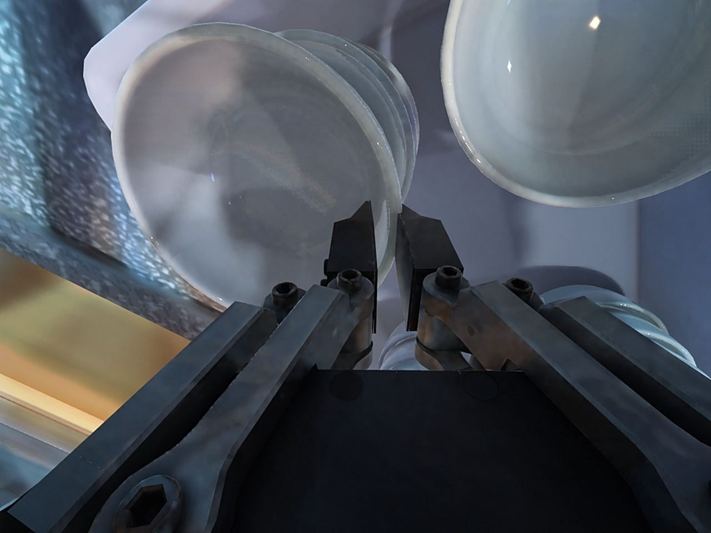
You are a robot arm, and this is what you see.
Query: Depth to the point at (440, 303), please. Answer in mm.
Result: 64mm.
Query: What distance separates the point at (440, 303) from the point at (203, 241), in mm?
Result: 132mm.
Query: Is it the case that the point at (191, 196) is closer to the camera than the point at (617, 219)?
Result: Yes.
Query: Measure the point at (258, 233) to the point at (326, 317), straight line. Answer in mm.
Result: 134mm.
Query: what is distance of the point at (326, 317) to the camera
Answer in mm.
Result: 49mm.
Query: Identify whichever of the point at (203, 241) and the point at (88, 462) lies farther from the camera.
Result: The point at (203, 241).
